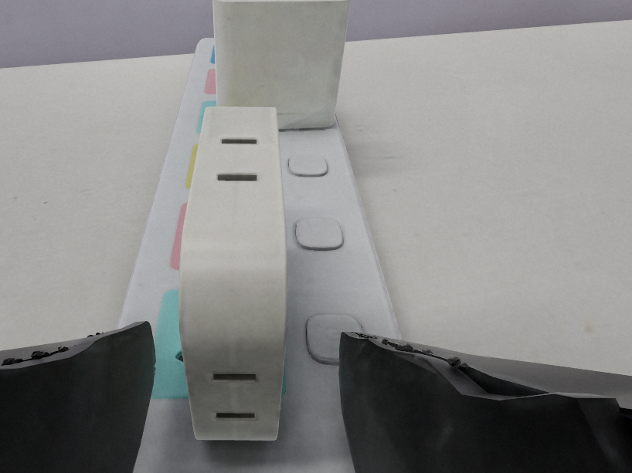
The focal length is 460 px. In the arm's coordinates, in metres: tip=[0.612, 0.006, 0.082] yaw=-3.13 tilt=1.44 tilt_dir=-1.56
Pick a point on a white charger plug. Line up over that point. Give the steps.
White charger plug: pixel (257, 26)
Spot straight below the gripper: (244, 403)
Offset right in the image: about 0.003 m
Offset up in the image: about 0.130 m
Image right, in the arm's axes = (cos(yaw), sin(yaw)) = (cos(-3.13), sin(-3.13)) = (-1.000, -0.012)
Image up, in the arm's axes = (-sin(yaw), cos(yaw)) = (0.012, -1.000)
Move = offset right * image right + offset up * image up = 0.003 * (-1.000, -0.012) + 0.130 * (0.012, -1.000) = (-0.001, -0.130) m
Target = tip + move = (0.612, 0.006) + (-0.001, -0.130) = (0.611, -0.124) m
Length of the move = sqrt((-0.001)^2 + (-0.130)^2) = 0.130 m
Lined up to begin with (within 0.02 m)? 0.130 >= 0.02, so no
